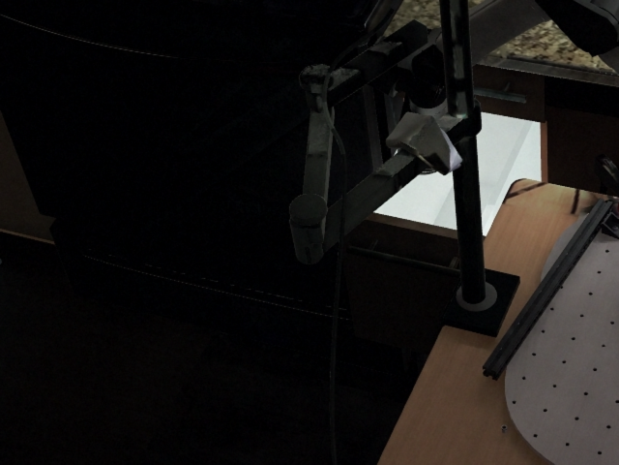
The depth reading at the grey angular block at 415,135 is 159cm.
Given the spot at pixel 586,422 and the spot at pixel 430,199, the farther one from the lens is the spot at pixel 430,199.
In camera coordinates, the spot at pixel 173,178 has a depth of 251cm.
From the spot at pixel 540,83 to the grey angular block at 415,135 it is 60cm.
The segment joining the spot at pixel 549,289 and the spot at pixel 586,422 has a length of 20cm.
